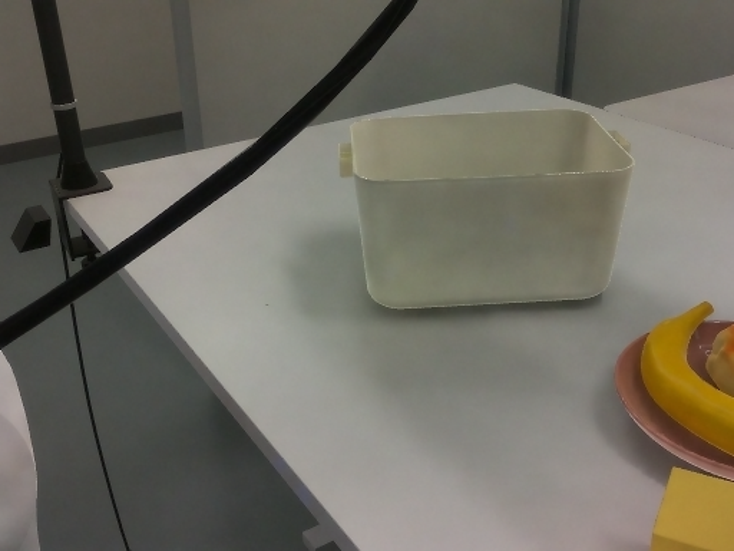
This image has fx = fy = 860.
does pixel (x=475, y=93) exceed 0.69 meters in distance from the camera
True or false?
True
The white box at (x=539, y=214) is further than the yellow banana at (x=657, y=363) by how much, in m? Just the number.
0.10
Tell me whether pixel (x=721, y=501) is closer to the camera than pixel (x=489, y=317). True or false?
True
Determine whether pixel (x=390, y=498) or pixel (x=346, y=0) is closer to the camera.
pixel (x=390, y=498)
